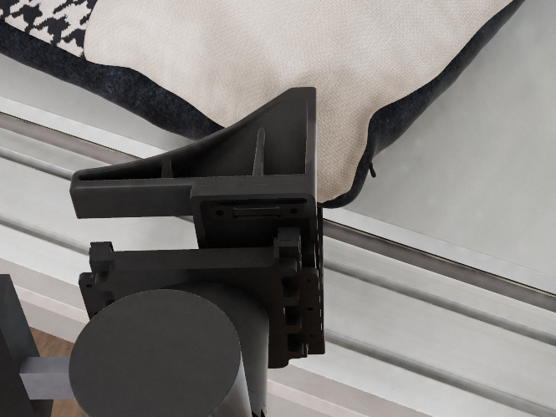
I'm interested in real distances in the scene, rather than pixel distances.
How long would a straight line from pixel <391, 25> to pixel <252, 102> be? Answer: 7.9 centimeters
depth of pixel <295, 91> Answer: 55.3 centimeters
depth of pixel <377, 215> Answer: 67.4 centimeters
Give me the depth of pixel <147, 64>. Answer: 63.3 centimeters
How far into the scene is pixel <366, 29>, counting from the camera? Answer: 60.1 centimeters
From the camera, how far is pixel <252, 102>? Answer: 59.5 centimeters
